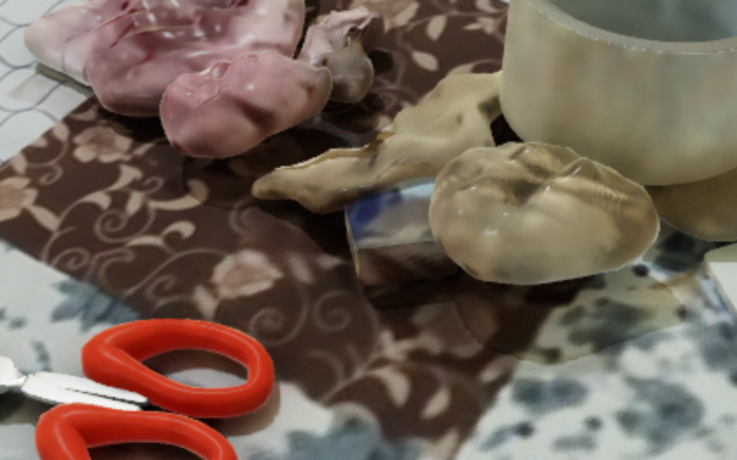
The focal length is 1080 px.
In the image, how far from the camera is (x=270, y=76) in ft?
1.172

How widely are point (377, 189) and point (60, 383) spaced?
0.109 meters

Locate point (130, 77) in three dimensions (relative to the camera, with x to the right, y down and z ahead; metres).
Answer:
(-0.084, -0.054, 0.382)

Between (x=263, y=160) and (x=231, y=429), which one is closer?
(x=231, y=429)

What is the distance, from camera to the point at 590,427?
0.922 ft

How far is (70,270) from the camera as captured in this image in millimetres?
339

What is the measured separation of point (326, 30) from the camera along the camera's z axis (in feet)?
1.317

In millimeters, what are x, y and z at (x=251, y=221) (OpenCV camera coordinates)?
(-38, -3, 351)

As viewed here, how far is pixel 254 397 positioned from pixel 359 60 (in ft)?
0.489

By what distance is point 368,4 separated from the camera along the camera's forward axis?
0.446m

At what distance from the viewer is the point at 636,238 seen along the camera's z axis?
0.299m

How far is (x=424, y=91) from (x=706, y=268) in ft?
0.421

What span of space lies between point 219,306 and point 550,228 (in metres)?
0.102

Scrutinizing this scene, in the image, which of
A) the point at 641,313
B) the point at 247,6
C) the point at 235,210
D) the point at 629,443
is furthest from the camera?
the point at 247,6

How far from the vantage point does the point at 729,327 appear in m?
0.303

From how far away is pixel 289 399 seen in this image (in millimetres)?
295

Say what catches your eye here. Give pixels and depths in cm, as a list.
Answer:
- elongated tan scrap [426, 146]: 33.8 cm
- packing tape roll [648, 23]: 38.2 cm
- scissors [112, 362]: 29.1 cm
- pink crumpled bag [235, 53]: 38.0 cm

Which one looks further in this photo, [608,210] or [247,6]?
[247,6]
